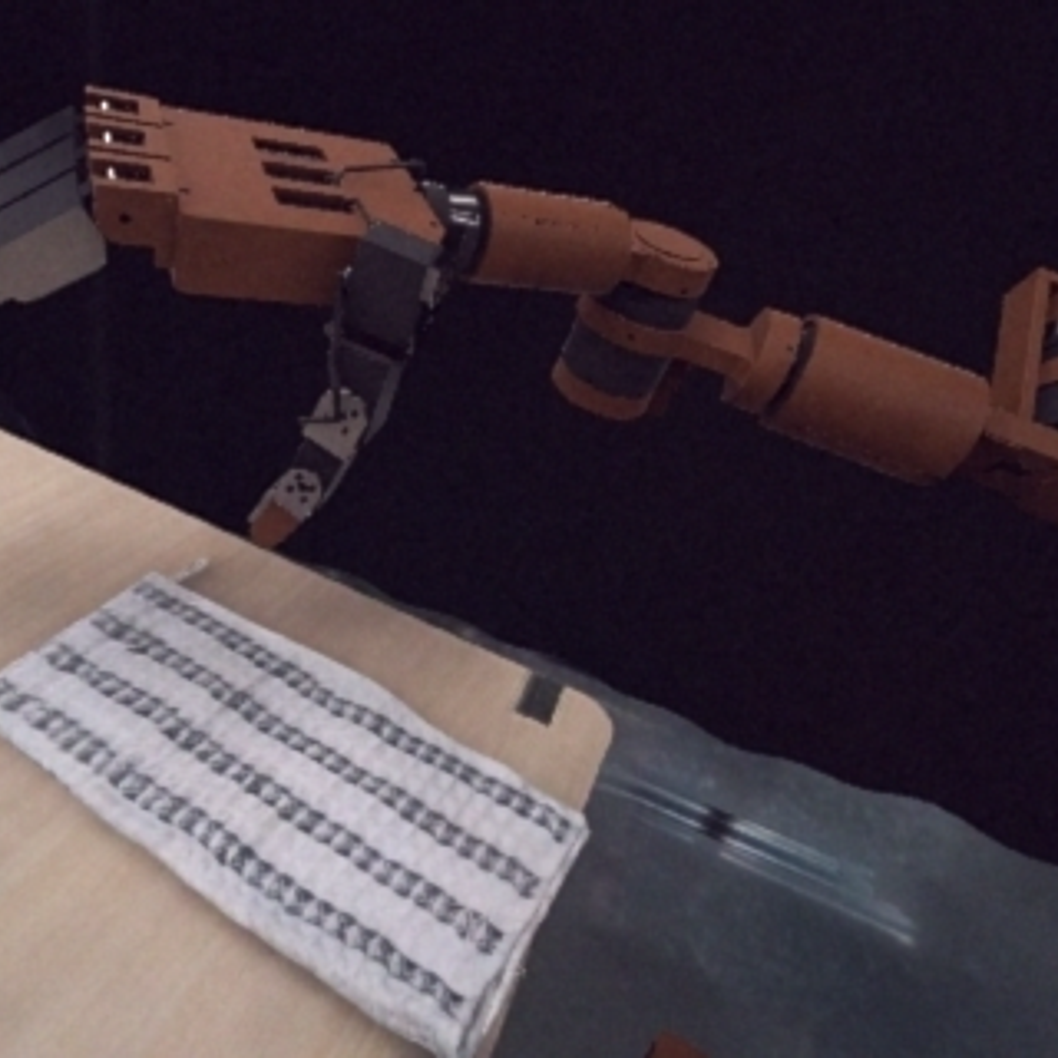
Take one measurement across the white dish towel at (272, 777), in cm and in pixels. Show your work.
Actual span ~ 27.6 cm
Edge pixels: (60, 634), (525, 948)
Span in the image = sqrt((525 - 60)**2 + (948 - 634)**2) = 561 px
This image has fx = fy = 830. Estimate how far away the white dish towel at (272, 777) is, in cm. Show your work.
Distance from the camera = focal length * actual span / span in the image = 830 * 27.6 / 561 = 40.8 cm
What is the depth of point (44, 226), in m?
0.33
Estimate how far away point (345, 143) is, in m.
0.44
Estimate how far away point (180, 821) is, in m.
0.35
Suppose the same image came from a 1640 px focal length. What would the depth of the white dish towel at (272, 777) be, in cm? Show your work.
Distance from the camera = focal length * actual span / span in the image = 1640 * 27.6 / 561 = 80.7 cm
